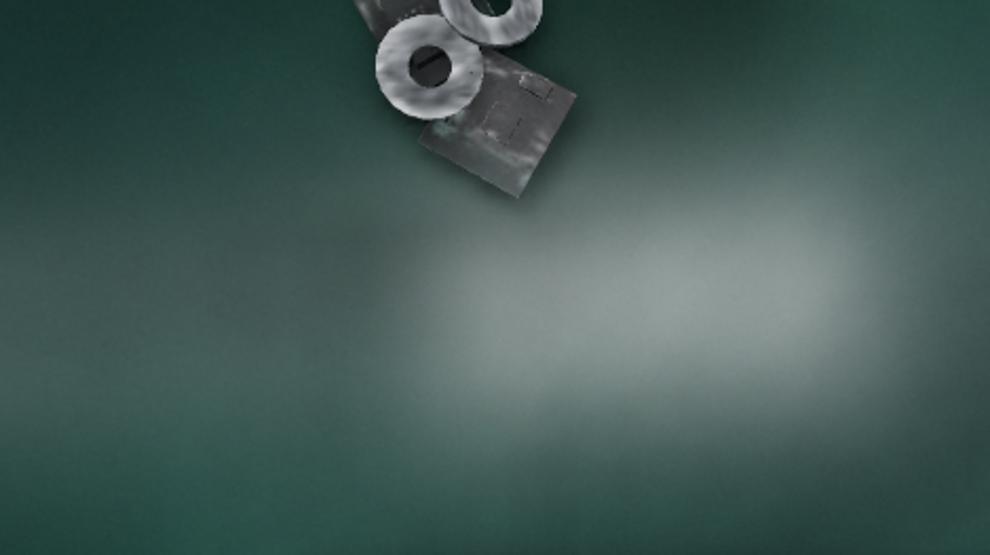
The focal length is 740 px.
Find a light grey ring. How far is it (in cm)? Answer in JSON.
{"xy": [416, 36], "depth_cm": 23.5}
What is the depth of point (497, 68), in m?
0.239
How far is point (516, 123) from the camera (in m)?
0.236
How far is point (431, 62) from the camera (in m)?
0.244
